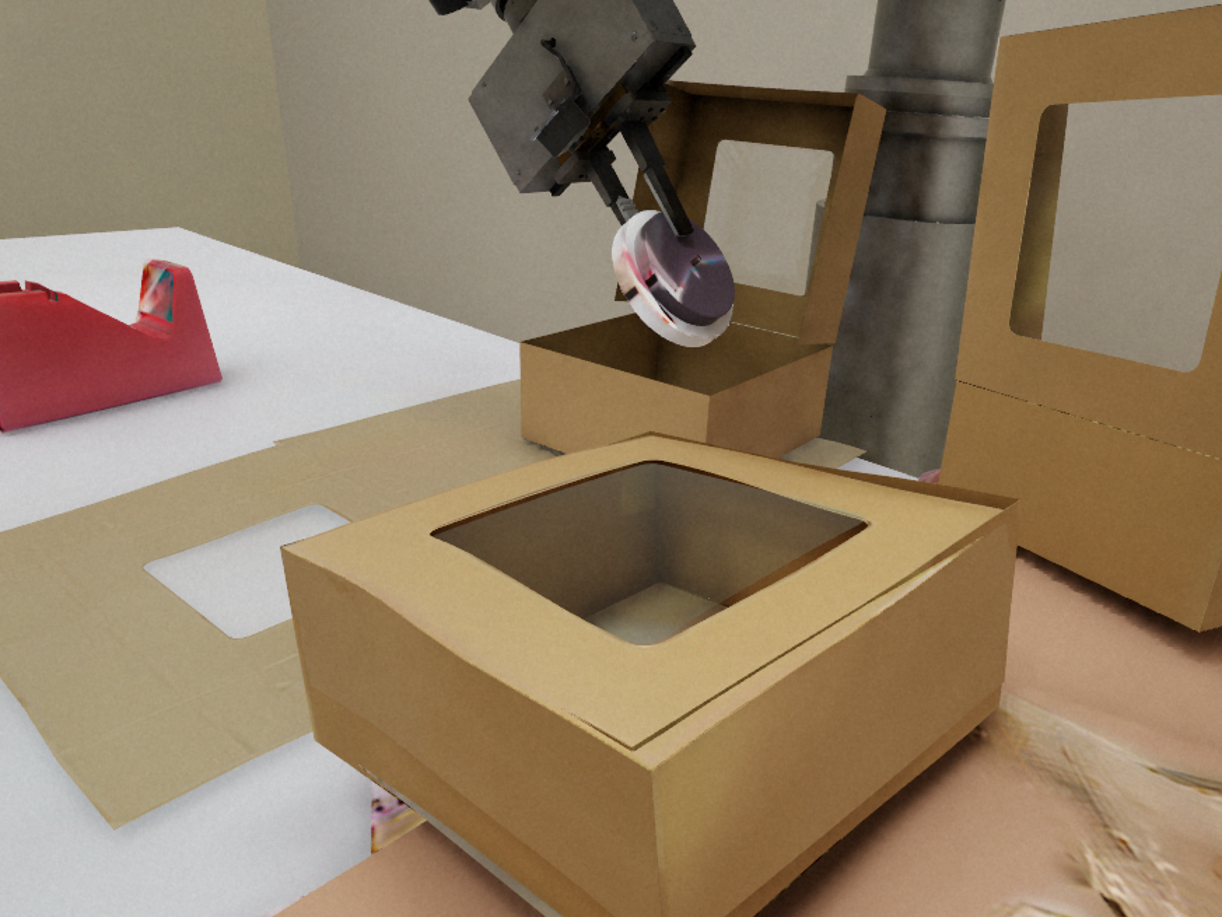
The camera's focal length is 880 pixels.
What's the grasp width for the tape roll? roughly 91 millimetres
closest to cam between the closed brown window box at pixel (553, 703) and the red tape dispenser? The nearer one is the closed brown window box.
